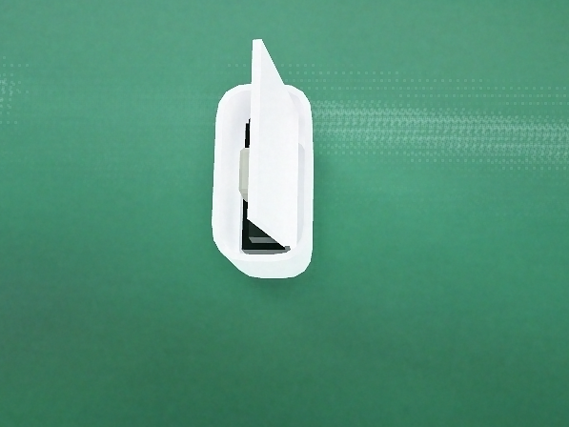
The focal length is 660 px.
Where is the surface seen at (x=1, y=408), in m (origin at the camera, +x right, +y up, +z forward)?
(-0.092, -0.063, 0.216)

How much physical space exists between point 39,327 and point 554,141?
0.185m

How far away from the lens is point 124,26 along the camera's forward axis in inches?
9.50

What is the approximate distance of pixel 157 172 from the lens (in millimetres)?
229

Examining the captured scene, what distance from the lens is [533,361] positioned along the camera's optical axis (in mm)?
210

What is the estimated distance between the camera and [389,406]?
0.687ft

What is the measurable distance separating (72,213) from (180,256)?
4.1 cm

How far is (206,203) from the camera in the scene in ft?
0.742

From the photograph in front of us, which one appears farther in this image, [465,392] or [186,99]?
[186,99]

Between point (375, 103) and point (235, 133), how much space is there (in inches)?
2.21

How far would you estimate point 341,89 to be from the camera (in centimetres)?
23.2

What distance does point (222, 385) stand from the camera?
21.4cm

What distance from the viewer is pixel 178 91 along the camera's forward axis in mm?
235

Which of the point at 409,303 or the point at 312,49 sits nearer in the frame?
the point at 409,303

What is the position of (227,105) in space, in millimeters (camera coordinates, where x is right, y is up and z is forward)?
(-16, 30, 182)

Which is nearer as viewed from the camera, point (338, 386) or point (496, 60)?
point (338, 386)

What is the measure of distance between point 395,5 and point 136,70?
96 mm
